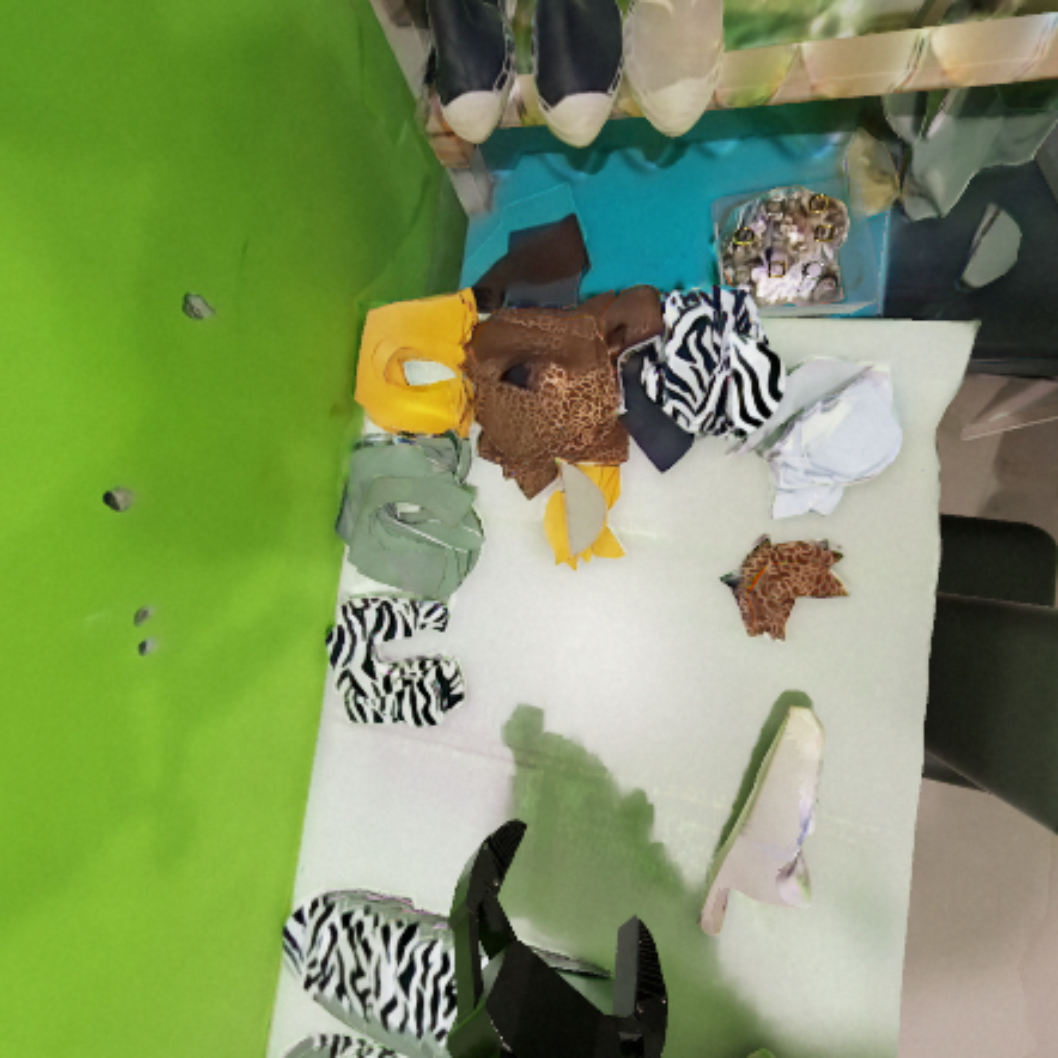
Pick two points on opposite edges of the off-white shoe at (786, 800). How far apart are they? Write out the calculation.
Real size ≈ 17.5 cm
Edges: (756, 901), (813, 712)
Size in pixels = √((813 - 756)² + (901 - 712)²) = 197 px
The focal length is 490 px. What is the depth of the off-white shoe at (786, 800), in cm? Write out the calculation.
Distance from the camera = focal length · real size / size in pixels = 490 · 17.5 / 197 = 43.5 cm
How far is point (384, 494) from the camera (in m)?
0.58
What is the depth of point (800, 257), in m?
0.59
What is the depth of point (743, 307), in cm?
48.2
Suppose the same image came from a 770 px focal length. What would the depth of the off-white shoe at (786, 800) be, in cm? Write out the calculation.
Distance from the camera = focal length · real size / size in pixels = 770 · 17.5 / 197 = 68.4 cm
